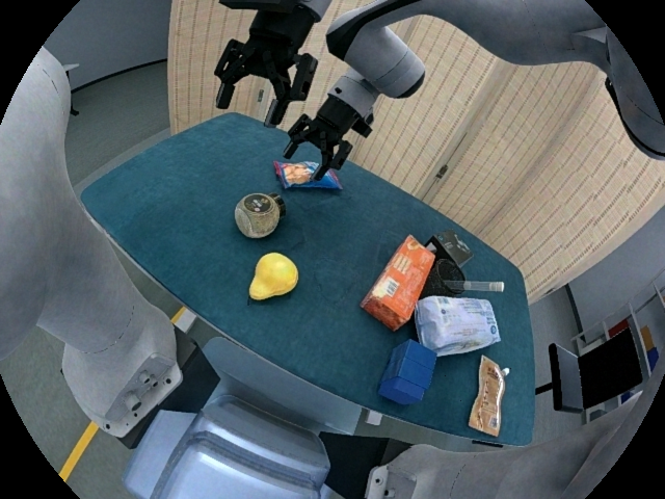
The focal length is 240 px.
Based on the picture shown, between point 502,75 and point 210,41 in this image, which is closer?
point 502,75

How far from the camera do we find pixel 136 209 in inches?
16.93

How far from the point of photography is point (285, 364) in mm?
357

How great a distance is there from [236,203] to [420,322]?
481 millimetres

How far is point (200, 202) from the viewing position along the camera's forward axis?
1.659 ft

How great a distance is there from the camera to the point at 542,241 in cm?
76.3

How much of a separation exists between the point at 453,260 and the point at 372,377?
1.125 feet

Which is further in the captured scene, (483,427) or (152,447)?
(152,447)

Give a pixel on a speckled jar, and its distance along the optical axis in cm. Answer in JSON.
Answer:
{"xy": [262, 215], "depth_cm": 45.4}

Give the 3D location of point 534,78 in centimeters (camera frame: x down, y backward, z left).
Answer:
(-57.2, -47.1, -67.7)

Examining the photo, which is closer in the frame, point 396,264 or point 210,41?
point 396,264

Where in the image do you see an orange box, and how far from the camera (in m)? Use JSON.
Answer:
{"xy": [384, 297], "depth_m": 0.438}

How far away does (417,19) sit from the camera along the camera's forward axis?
0.590 m

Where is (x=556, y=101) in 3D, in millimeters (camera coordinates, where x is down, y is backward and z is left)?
(-571, -529, -864)

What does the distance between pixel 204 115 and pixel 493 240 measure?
5.040 ft

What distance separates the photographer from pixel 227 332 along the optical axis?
35.8cm

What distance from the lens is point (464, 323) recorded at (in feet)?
1.377

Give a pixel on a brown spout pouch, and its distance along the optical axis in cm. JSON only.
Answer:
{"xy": [486, 413], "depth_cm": 36.7}

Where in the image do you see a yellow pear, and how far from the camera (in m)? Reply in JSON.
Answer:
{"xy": [280, 269], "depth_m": 0.386}

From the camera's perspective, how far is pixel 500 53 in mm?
163

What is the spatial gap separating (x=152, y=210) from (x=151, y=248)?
113 millimetres
